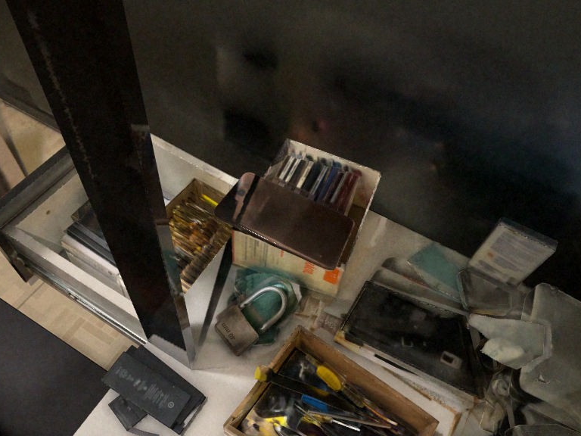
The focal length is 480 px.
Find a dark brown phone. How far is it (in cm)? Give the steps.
Position in the image: (268, 203)
Edge pixels: (227, 193), (344, 247)
Size in pixels = √((344 − 227)² + (247 − 193)²) = 129 px
Real size ≈ 15.1 cm
Distance = focal length × real size / size in pixels = 480 × 15.1 / 129 = 56.2 cm
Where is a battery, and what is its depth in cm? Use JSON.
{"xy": [143, 351], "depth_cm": 53.5}
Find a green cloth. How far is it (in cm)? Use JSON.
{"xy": [262, 305], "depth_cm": 56.8}
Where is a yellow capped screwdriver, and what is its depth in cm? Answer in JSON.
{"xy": [324, 396], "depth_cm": 48.1}
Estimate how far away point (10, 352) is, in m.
1.204
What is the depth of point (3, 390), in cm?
115.1
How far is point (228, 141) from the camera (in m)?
1.403
